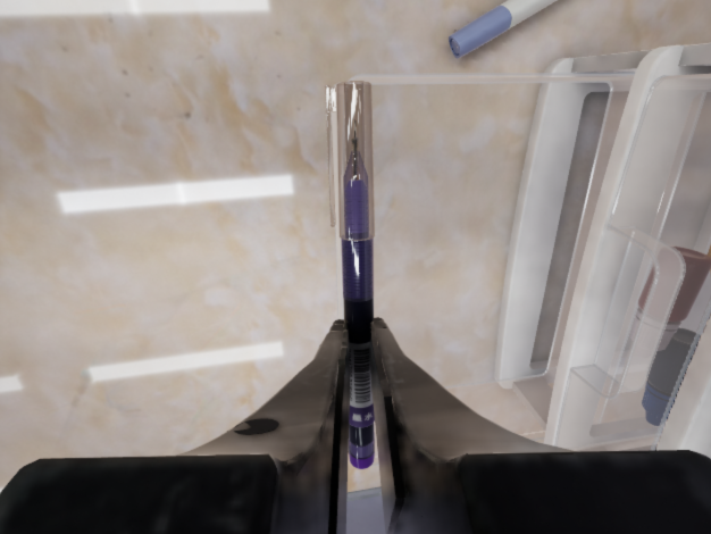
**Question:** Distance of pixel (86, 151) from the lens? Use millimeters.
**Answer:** I'd estimate 203 millimeters.

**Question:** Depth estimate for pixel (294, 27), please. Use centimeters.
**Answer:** About 19.6 centimeters from the camera.

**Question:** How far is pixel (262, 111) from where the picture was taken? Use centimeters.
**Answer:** Roughly 20.9 centimeters from the viewpoint.

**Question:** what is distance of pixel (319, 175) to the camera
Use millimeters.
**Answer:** Looks like 227 millimeters.

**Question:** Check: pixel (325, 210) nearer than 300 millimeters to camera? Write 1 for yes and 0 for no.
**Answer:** 1

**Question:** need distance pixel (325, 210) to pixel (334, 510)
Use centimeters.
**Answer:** The distance is about 17.9 centimeters.

